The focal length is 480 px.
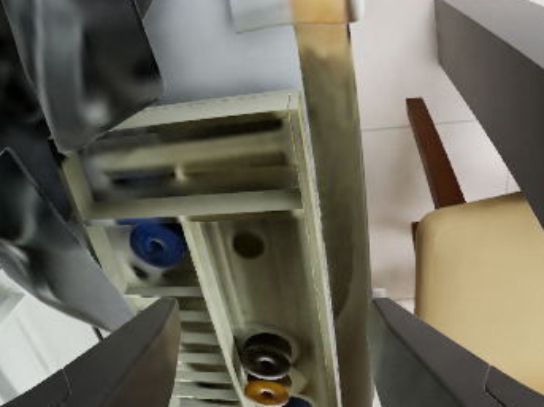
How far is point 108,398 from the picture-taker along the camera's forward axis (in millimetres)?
62

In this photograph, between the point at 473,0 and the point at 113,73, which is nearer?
the point at 113,73

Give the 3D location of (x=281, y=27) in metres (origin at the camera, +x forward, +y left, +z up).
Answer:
(0.135, -0.003, 0.052)

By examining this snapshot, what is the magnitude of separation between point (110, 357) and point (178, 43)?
0.337ft

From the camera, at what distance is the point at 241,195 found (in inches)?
6.33

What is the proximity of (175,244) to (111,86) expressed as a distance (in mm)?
68

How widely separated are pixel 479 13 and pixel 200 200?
584mm

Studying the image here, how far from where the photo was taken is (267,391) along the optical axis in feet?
0.693

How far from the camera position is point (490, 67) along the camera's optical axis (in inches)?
19.83

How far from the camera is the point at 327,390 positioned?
0.697ft

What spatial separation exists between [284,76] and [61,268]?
0.326ft

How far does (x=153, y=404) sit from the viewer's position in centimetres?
8.2

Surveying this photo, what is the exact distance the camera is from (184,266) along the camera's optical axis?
0.185 meters

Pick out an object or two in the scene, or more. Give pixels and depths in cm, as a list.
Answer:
- orange bobbin (260, 388): 20.4 cm

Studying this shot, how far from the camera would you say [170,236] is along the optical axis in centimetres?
16.6

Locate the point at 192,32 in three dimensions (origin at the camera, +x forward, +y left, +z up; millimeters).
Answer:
(140, 25, 53)

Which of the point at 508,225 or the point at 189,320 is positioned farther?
the point at 508,225

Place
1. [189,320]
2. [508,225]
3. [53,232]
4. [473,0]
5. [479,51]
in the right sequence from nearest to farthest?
[53,232] → [189,320] → [508,225] → [479,51] → [473,0]
